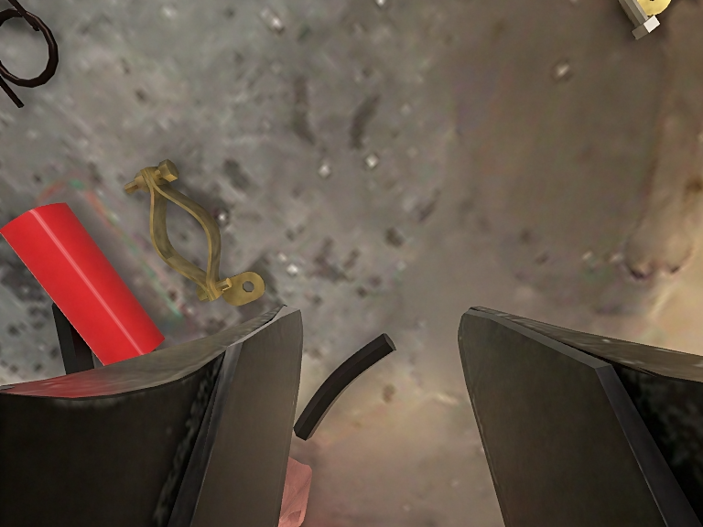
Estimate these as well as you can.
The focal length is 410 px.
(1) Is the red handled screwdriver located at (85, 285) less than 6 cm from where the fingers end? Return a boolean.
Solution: false
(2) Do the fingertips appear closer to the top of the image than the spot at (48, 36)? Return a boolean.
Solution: false
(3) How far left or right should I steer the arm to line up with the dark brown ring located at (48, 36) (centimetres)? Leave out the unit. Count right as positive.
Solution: -13.3
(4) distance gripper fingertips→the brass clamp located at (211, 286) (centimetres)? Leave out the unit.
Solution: 11.0
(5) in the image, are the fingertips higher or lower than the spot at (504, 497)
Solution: higher
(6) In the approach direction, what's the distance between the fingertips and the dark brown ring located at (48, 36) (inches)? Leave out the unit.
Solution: 4.7
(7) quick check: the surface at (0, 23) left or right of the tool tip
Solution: left
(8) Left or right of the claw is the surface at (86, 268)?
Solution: left
